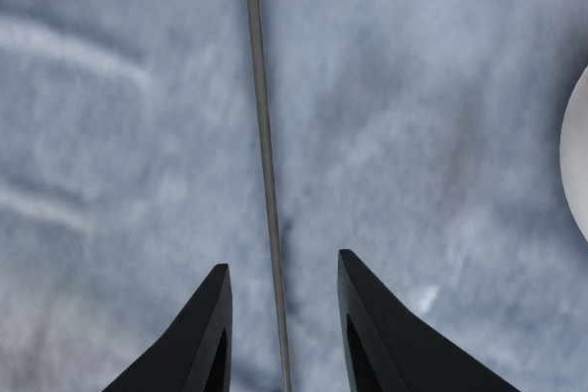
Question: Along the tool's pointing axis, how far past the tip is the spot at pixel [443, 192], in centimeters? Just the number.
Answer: 8.7

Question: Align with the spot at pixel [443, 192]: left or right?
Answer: right

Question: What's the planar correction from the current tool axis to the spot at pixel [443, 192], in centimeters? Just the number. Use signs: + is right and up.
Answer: (7.6, -3.8)

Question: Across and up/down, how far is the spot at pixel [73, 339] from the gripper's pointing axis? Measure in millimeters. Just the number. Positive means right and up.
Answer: (-94, -90)

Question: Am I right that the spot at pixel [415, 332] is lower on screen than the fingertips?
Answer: yes

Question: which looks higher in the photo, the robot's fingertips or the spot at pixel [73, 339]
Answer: the robot's fingertips

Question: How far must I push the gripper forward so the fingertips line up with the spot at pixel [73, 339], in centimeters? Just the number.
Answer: 6.0

